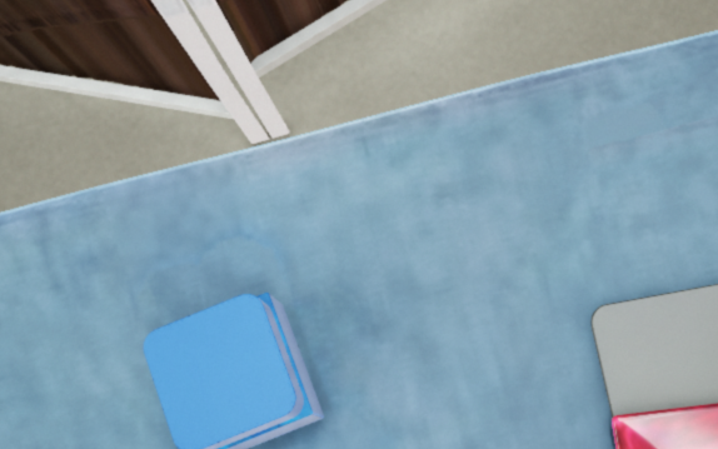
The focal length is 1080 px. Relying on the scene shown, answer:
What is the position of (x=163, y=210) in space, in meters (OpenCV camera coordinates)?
(-0.103, -0.007, 0.569)

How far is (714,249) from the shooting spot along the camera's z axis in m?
0.531

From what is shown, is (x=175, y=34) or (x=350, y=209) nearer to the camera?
(x=350, y=209)

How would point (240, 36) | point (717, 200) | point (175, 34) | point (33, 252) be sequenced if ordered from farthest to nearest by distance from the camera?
point (240, 36) > point (175, 34) > point (33, 252) > point (717, 200)

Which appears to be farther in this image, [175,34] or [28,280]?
[175,34]

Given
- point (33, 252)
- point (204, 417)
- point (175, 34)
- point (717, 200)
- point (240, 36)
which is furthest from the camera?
point (240, 36)

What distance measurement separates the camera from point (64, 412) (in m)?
0.551

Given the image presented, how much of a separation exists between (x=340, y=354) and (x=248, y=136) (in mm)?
806

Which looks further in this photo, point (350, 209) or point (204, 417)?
point (350, 209)

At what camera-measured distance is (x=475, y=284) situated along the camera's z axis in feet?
1.776

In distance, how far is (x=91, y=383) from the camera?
0.553m

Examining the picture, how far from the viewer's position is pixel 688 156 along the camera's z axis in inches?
21.39

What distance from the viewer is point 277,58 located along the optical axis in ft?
3.764

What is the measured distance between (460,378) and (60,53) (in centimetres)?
83.7

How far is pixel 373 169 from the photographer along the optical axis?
1.841 feet

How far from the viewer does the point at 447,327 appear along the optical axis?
1.766 feet

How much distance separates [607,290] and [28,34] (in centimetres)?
82.8

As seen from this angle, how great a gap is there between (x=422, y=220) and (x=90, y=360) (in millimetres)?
185

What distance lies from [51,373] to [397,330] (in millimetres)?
180

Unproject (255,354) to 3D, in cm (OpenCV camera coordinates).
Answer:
(-4.7, 5.9, 48.6)

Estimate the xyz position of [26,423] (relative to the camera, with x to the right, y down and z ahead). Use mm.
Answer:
(-170, 102, 552)

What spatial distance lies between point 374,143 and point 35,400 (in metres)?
0.219

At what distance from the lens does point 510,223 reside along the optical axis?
546mm
